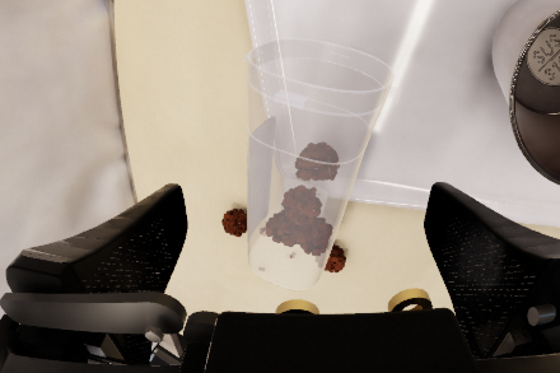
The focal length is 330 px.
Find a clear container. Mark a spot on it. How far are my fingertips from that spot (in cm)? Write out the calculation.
Where the fingertips would meet: pixel (308, 203), depth ≈ 12.7 cm
Clear container: pixel (289, 99), depth ≈ 14.2 cm
Forward = object depth − fingertip depth = 14.2 − 12.7 = 1.5 cm
Right of the fingertips ≈ -0.8 cm
Down from the fingertips ≈ -4.4 cm
Total distance = √(forward² + right² + down²) = √(1.5² + (-0.8)² + (-4.4)²) = 4.7 cm
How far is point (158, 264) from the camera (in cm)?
10.2
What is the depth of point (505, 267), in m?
0.073
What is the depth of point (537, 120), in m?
0.162
